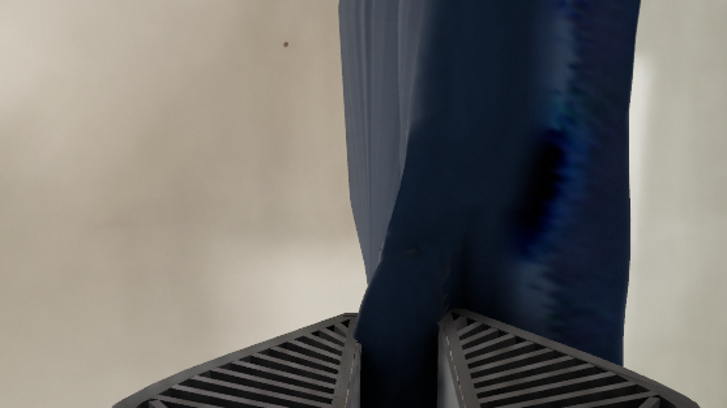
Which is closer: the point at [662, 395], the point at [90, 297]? the point at [662, 395]
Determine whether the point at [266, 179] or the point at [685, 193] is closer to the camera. the point at [266, 179]
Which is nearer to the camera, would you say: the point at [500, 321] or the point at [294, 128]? the point at [500, 321]
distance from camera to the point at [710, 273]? 71.6 cm
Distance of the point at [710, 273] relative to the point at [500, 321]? 63.0 cm
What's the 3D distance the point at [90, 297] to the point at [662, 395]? 39.6 cm
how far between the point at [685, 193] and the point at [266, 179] 36.5 cm
